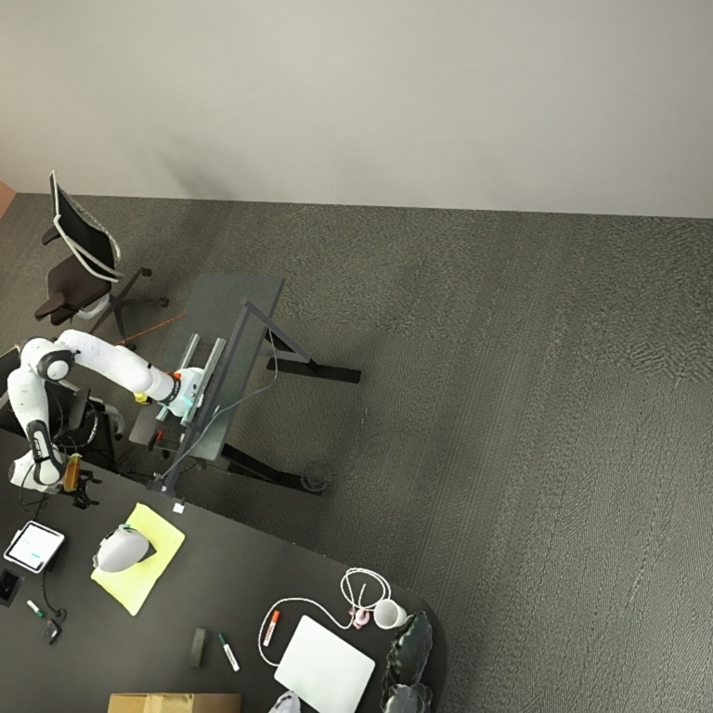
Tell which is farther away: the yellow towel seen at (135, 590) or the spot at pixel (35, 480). the yellow towel seen at (135, 590)
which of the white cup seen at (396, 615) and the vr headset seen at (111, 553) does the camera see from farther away the vr headset
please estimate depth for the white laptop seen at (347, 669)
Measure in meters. ~2.00 meters
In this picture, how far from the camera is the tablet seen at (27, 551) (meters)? ~2.73 meters
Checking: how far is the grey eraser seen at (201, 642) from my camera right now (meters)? ~2.24 meters
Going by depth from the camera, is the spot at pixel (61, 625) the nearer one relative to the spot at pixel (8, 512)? yep
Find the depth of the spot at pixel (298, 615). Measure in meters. ~2.16 meters
